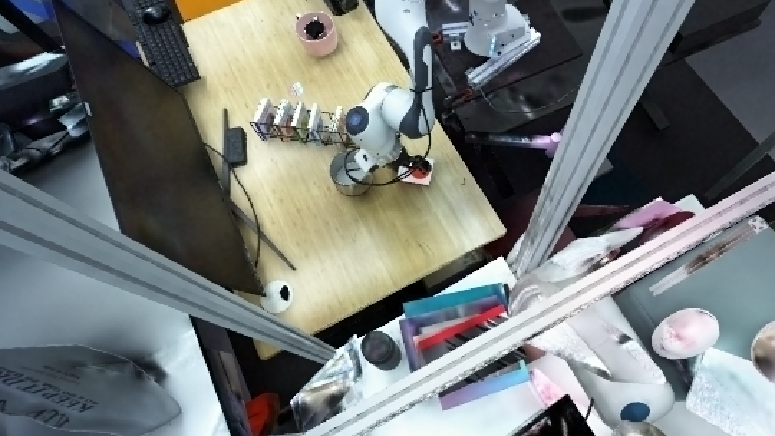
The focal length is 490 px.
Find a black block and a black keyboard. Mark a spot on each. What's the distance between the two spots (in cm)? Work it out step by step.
Black block: at (238, 152), depth ≈ 146.8 cm
Black keyboard: at (174, 58), depth ≈ 154.2 cm
Gap across the image ≈ 39.3 cm
Depth gap = 154.2 - 146.8 = 7.4 cm
Straight-line distance = sqrt(gap across the image^2 + depth gap^2) = sqrt(39.3^2 + 7.4^2) = 40.0 cm
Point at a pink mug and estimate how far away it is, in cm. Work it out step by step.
Position in the image: (316, 45)
Opposite edges: (316, 11), (316, 55)
Apparent size = 55 - 11 = 44 px
Physical size ≈ 15.0 cm
Distance from the camera = focal length * physical size / apparent size = 490 * 15.0 / 44 = 167.0 cm
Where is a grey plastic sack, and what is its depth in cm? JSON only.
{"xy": [43, 376], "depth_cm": 99.3}
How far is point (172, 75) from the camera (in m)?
1.516
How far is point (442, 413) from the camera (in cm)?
128.1
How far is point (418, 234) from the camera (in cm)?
140.8
